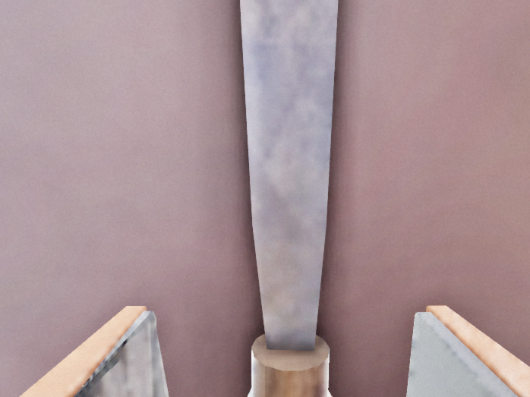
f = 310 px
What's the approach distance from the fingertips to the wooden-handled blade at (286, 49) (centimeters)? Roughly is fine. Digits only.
2
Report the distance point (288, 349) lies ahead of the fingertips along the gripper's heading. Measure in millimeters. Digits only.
16
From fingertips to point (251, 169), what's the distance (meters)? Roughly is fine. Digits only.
0.05
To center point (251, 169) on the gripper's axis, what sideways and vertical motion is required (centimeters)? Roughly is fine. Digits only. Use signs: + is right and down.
-1, -4
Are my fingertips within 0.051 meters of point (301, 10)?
no
